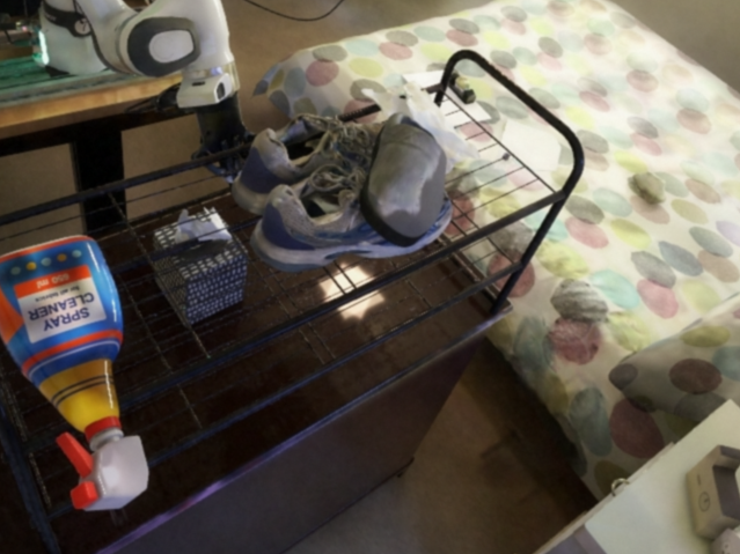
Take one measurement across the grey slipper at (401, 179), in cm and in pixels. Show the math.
Physical size: about 9.3 cm
Opposite edges: (369, 170), (443, 191)
Size in the image = sqrt((443 - 369)^2 + (191 - 170)^2) = 77 px
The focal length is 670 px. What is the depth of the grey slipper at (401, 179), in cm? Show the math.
Depth = focal length * physical size / size in the image = 670 * 9.3 / 77 = 80.9 cm
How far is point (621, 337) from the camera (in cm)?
172.8
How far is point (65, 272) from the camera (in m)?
0.687
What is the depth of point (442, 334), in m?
1.181
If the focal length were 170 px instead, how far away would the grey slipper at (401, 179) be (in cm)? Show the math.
Depth = focal length * physical size / size in the image = 170 * 9.3 / 77 = 20.5 cm
